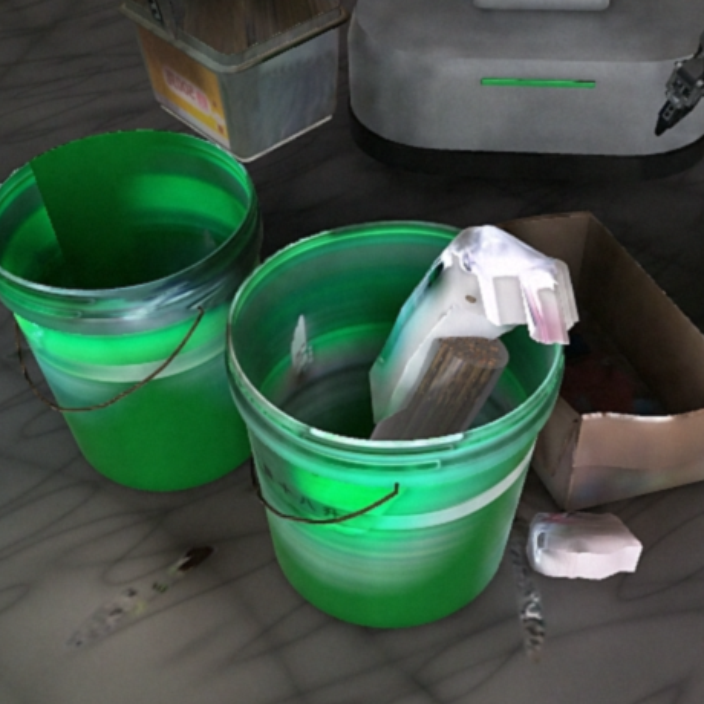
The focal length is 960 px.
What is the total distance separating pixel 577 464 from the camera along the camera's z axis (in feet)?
3.415

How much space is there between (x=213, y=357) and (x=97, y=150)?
29.4cm

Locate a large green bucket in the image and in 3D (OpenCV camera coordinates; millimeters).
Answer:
[86,294], at (-250, -54, 901)

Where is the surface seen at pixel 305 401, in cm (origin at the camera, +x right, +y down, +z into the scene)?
(-5.3, 5.6, 108.4)

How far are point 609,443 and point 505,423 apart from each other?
0.924 feet

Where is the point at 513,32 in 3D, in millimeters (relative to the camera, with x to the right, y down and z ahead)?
(231, -456, 1372)

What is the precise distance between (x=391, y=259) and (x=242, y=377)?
0.250 metres

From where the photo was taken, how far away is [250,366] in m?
0.946

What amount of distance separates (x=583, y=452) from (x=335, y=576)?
0.979 ft

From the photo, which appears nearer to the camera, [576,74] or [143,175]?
[143,175]

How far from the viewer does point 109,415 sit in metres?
1.043

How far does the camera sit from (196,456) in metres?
1.109

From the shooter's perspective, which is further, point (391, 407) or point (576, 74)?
point (576, 74)

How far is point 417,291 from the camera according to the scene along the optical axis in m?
0.880

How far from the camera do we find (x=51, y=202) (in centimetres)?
111.0

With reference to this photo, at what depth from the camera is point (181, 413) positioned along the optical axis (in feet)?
3.438

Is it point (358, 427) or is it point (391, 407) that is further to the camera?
point (358, 427)

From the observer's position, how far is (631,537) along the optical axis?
98.9 cm
